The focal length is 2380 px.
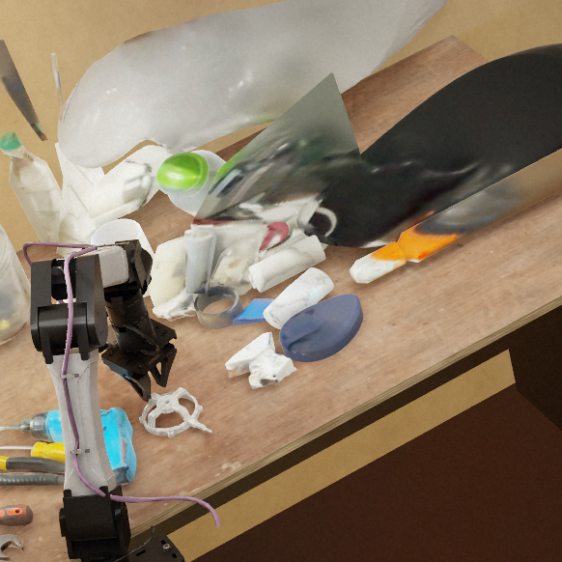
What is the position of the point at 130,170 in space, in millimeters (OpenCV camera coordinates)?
(-243, -179, 3859)

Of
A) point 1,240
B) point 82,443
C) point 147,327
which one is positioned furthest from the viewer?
point 1,240

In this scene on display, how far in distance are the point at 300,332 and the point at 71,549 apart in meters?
0.591

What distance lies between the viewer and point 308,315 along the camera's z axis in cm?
368.1

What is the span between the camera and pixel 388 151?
12.658ft

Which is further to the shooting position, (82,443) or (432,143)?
(432,143)

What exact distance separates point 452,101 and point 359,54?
0.642ft

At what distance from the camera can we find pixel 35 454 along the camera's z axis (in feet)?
11.773

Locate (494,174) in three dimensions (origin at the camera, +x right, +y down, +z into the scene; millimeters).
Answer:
(342, -171, 3814)

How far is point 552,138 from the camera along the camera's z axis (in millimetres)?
3852

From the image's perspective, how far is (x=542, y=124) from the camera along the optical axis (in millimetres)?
3872

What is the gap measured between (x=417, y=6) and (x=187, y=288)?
71.4 centimetres

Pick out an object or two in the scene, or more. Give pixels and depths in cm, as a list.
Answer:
- yellow handled pliers (2, 478): 355.1 cm
- white irregular block (263, 362): 362.8 cm
- big translucent bag (226, 91): 393.5 cm
- white spoked wheel (166, 401): 359.6 cm
- translucent bottle (41, 194): 390.2 cm
- black bag (390, 179): 382.3 cm

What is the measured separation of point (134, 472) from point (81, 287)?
0.420 metres

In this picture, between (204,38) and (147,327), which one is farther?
(204,38)

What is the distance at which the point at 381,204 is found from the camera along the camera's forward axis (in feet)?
12.465

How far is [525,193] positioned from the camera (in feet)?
12.424

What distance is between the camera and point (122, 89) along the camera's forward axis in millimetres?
3894
